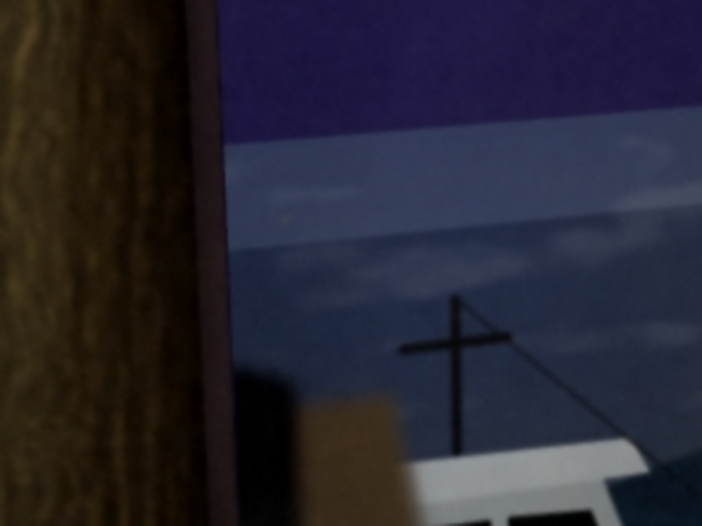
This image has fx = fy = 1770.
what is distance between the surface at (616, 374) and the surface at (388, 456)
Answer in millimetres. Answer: ~22 mm
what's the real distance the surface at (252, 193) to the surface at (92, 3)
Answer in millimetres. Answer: ~21 mm
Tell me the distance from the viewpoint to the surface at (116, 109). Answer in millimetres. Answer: ~152 mm
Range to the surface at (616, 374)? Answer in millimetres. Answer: ~160 mm
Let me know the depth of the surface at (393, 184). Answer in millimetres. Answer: ~149 mm
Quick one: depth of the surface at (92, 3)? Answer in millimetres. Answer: ~149 mm
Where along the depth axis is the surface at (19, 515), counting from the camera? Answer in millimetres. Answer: ~159 mm
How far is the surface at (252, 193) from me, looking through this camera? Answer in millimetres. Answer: ~145 mm
